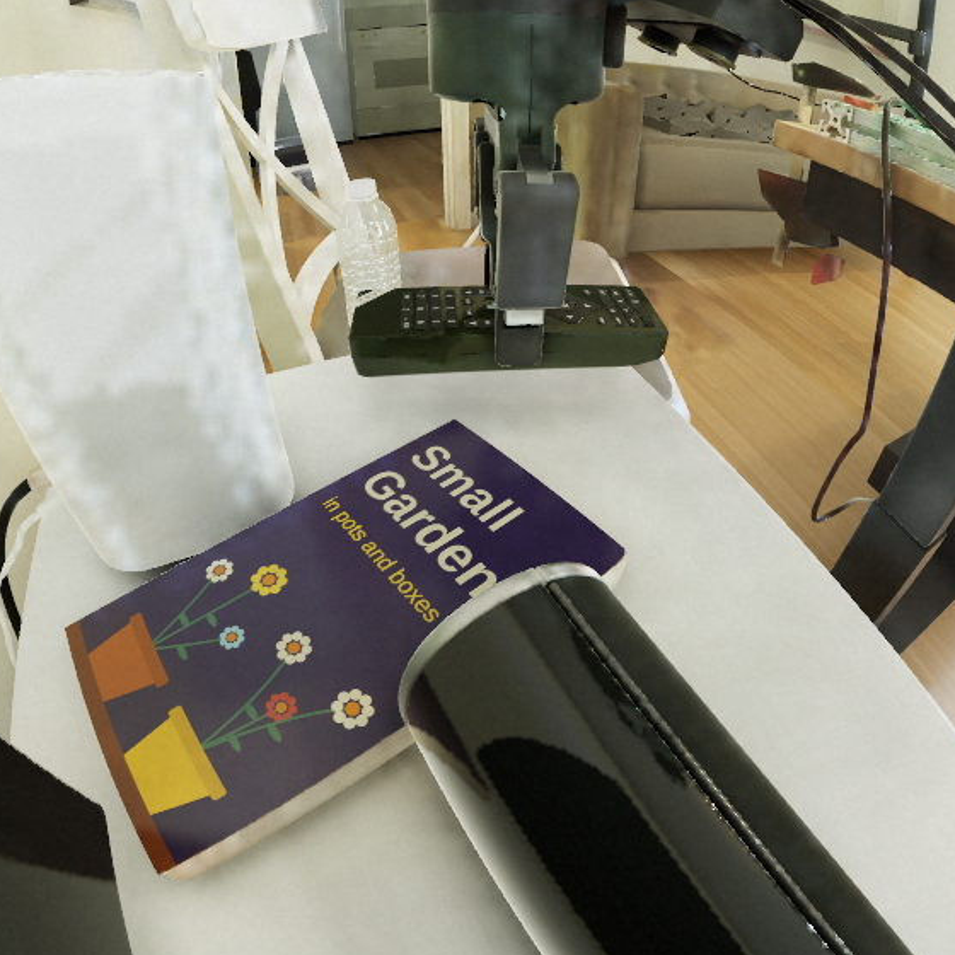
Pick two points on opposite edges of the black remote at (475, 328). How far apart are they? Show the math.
True size ≈ 15.9 cm
Endpoints: (347, 334), (663, 321)
Size in pixels = √((663 − 347)² + (334 − 321)²) = 316 px
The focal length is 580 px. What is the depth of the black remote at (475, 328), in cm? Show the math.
Depth = focal length × true size ÷ size in pixels = 580 × 15.9 ÷ 316 = 29.2 cm
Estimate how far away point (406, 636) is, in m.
0.178
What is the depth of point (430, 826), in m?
0.153
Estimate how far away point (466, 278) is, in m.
0.779
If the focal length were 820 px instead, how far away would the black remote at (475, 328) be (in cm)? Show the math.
Depth = focal length × true size ÷ size in pixels = 820 × 15.9 ÷ 316 = 41.3 cm
